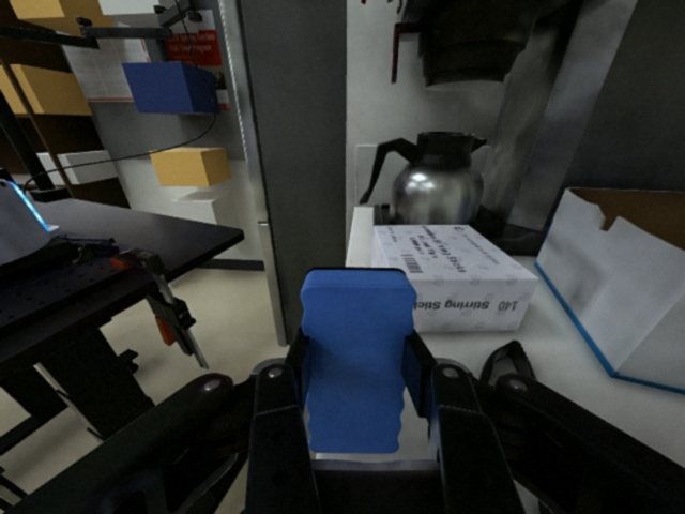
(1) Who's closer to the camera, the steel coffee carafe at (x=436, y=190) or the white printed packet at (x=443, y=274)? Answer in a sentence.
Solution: From the camera's viewpoint, the closer of the steel coffee carafe at (x=436, y=190) and the white printed packet at (x=443, y=274) is the white printed packet.
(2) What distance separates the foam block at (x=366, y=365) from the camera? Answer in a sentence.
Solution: The estimated depth of the foam block at (x=366, y=365) from the camera is 118 mm.
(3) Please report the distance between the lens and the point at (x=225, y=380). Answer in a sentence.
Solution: From the lens, the point at (x=225, y=380) is about 77 mm away.
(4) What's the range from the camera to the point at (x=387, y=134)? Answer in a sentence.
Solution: Seen from the camera, the point at (x=387, y=134) lies at a depth of 588 mm.
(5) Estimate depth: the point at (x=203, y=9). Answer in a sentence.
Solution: The photo places the point at (x=203, y=9) at a depth of 1247 mm.
